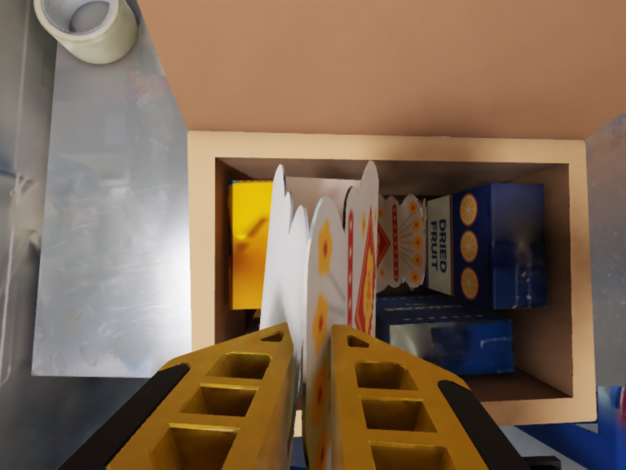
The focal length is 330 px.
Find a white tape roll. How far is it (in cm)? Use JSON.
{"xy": [87, 43], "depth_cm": 39.6}
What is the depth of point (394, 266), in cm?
35.8
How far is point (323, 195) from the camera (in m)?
0.180
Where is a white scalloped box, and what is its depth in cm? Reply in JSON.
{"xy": [313, 286], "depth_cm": 7.2}
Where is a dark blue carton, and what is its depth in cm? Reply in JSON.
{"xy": [471, 226], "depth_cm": 31.8}
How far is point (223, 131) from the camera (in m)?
0.248
